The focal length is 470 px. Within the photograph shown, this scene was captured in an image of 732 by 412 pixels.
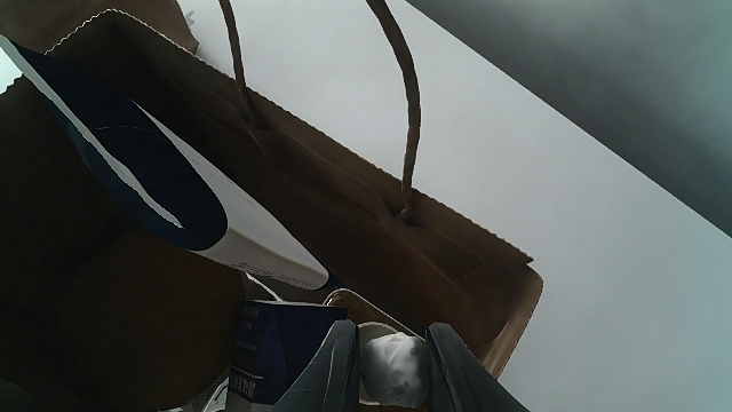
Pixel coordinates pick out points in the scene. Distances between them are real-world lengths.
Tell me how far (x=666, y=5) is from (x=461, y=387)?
0.470m

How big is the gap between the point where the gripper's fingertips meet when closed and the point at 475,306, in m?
0.086

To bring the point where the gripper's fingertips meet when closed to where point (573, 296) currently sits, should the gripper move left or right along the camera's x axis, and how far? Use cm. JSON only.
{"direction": "right", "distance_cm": 16.8}

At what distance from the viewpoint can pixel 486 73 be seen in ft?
1.532

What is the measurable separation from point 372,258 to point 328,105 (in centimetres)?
21.5

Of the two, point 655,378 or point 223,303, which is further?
point 655,378

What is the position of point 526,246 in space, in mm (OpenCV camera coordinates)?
(140, 35, 411)

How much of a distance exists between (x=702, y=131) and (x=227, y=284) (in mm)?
500

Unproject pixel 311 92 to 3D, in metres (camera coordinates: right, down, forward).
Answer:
(-0.053, -0.111, 0.459)

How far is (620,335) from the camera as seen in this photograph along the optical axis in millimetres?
388

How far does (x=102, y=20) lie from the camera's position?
0.175m

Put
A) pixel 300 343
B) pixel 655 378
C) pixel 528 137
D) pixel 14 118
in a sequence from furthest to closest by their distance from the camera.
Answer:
1. pixel 528 137
2. pixel 655 378
3. pixel 300 343
4. pixel 14 118

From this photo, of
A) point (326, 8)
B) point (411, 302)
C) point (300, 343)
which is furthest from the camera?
point (326, 8)

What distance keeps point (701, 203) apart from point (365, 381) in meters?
0.595

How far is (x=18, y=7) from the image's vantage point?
1.057 ft

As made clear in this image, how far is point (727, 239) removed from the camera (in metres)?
0.415

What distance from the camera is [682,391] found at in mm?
374

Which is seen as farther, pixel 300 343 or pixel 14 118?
pixel 300 343

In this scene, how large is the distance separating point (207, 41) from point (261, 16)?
0.199 ft

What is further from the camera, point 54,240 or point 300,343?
point 54,240

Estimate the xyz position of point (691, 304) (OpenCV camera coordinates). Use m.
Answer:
(0.273, 0.083, 0.396)

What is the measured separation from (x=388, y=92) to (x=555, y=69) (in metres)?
0.249

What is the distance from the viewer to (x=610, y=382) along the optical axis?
0.376 meters

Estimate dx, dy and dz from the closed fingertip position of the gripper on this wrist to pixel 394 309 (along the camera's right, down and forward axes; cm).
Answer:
(1.3, 3.8, 22.0)

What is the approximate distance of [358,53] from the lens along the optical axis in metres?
0.473

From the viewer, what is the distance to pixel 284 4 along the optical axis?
49.2 centimetres

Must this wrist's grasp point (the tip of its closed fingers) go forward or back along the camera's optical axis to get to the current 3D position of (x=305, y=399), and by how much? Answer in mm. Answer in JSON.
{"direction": "back", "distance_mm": 41}
